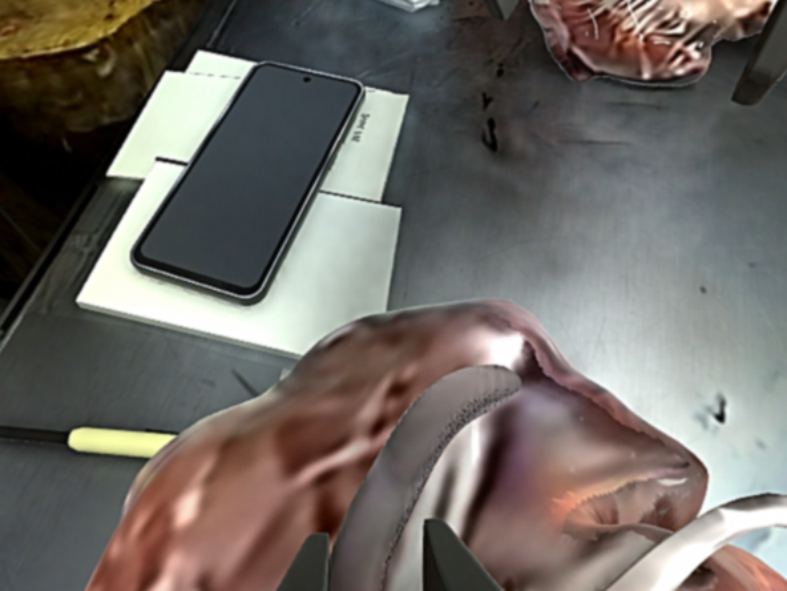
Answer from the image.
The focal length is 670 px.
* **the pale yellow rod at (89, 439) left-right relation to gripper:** Left.
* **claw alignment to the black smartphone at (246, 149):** Left: 6.2 cm, then up: 0.6 cm.
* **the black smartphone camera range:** 39.2 cm.
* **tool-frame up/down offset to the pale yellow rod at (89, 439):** Down: 9.9 cm.
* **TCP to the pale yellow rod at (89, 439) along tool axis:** 17.3 cm.
